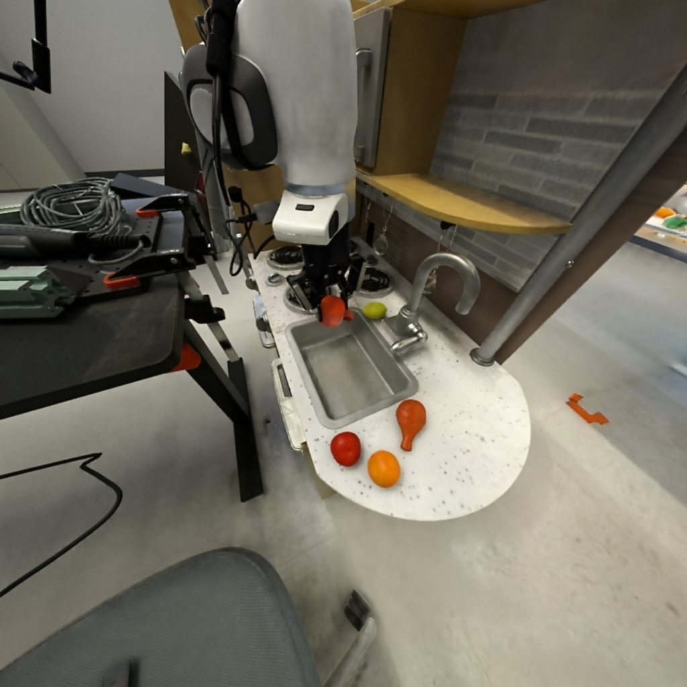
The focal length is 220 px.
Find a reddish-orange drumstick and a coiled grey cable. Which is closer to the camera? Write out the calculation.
Reddish-orange drumstick: at (408, 423), depth ≈ 32.2 cm
Coiled grey cable: at (45, 198), depth ≈ 36.6 cm
Depths: 32.2 < 36.6
Answer: reddish-orange drumstick
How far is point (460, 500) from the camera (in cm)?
28.0
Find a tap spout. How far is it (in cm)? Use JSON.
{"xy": [414, 300], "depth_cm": 39.0}
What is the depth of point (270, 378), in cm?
105.1
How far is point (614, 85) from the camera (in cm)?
20.5
